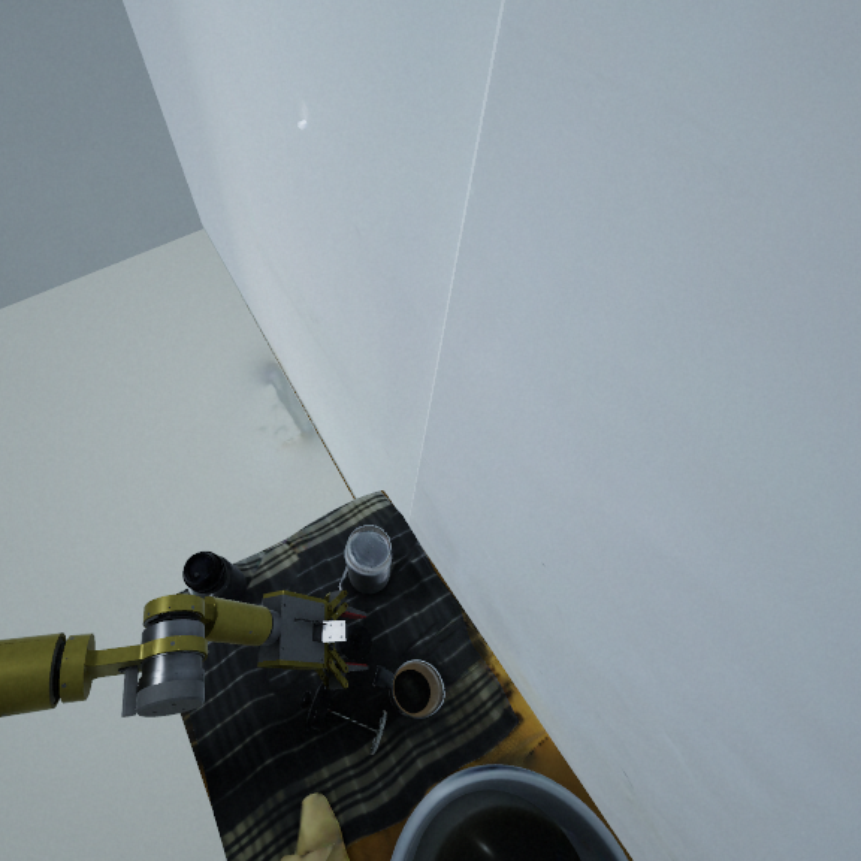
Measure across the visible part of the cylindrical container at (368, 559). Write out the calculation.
Real size: about 7.5 cm
Opposite edges: (345, 556), (391, 562)
Apparent size = sqrt((391 - 345)^2 + (562 - 556)^2) = 46 px
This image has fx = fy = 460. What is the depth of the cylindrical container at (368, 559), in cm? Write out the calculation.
Depth = focal length * real size / apparent size = 460 * 7.5 / 46 = 75.0 cm
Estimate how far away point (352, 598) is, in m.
0.847
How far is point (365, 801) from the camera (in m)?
0.696
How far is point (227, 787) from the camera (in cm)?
70.8
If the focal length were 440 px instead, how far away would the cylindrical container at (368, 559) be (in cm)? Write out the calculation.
Depth = focal length * real size / apparent size = 440 * 7.5 / 46 = 71.7 cm
